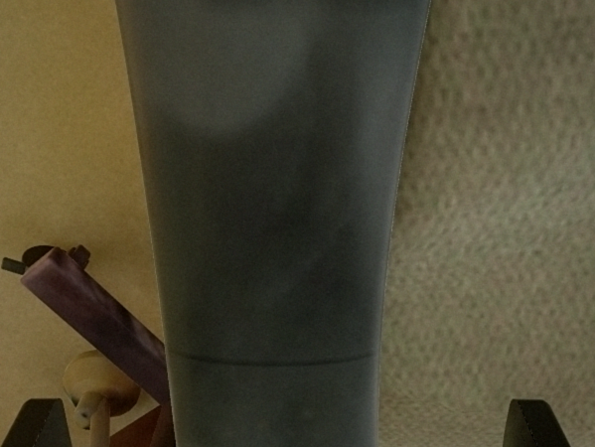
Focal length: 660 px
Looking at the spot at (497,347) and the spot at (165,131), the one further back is the spot at (497,347).
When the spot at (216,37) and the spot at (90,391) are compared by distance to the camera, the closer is the spot at (216,37).
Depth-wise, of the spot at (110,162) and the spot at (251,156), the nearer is the spot at (251,156).
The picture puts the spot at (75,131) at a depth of 85.6 cm.
